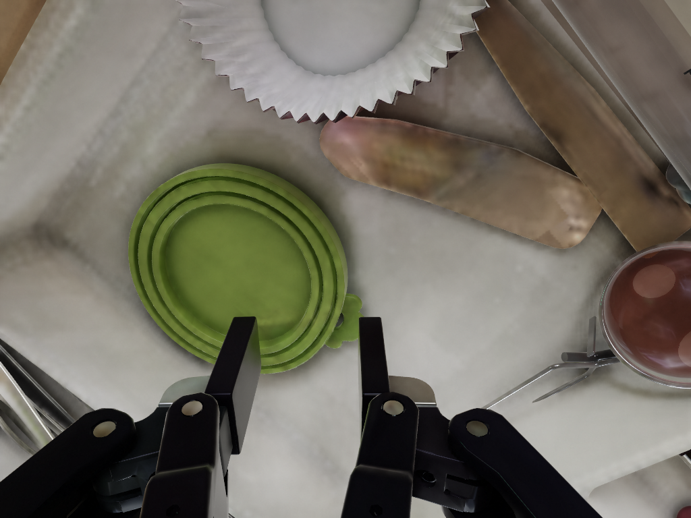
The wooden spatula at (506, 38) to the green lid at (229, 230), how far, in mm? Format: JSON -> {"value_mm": 121}
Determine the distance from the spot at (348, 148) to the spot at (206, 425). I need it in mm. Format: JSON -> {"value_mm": 105}
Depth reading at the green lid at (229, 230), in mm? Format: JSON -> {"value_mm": 198}
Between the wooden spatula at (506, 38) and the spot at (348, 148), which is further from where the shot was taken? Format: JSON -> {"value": "spot at (348, 148)"}
